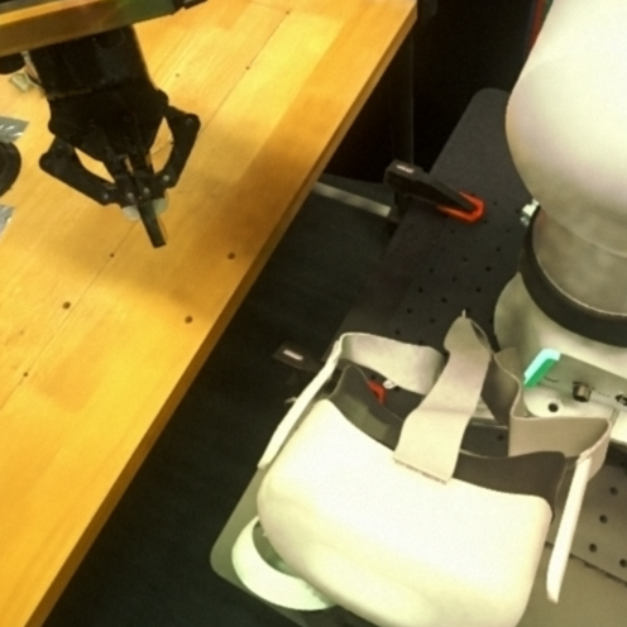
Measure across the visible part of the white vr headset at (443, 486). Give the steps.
Real span ≈ 18.9 cm
Endpoints: (303, 391), (564, 568)
Span in pixels = √((564 − 303)² + (568 − 391)²) = 315 px
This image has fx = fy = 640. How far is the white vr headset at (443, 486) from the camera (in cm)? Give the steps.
Depth = focal length × real span / span in pixels = 640 × 18.9 / 315 = 38.4 cm
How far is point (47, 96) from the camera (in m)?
0.46
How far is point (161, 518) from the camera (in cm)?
140.2
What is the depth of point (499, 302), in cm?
56.8
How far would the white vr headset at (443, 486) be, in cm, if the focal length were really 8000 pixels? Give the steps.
Depth = focal length × real span / span in pixels = 8000 × 18.9 / 315 = 480.0 cm
